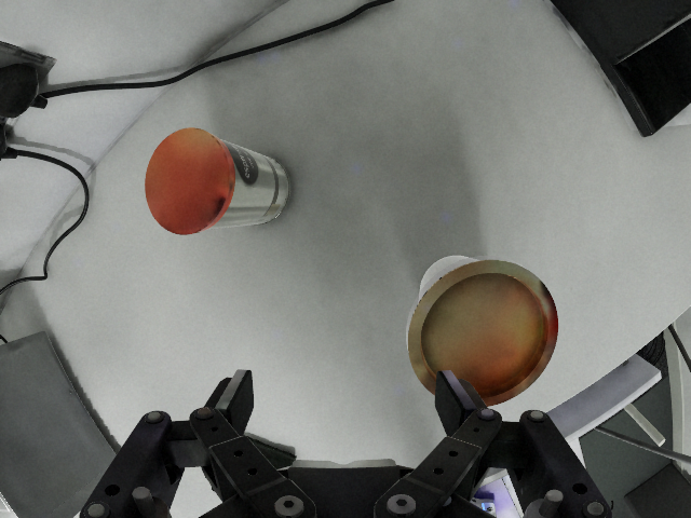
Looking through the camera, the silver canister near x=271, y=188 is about 28.9 cm away.
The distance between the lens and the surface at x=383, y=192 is 32.5 cm.
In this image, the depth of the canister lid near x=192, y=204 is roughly 21.5 cm.
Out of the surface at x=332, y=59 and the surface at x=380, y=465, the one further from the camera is the surface at x=332, y=59.
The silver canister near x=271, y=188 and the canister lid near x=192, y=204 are 8.8 cm apart.
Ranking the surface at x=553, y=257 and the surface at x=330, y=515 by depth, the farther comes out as the surface at x=553, y=257.
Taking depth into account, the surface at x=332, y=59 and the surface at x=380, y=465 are 35.3 cm apart.
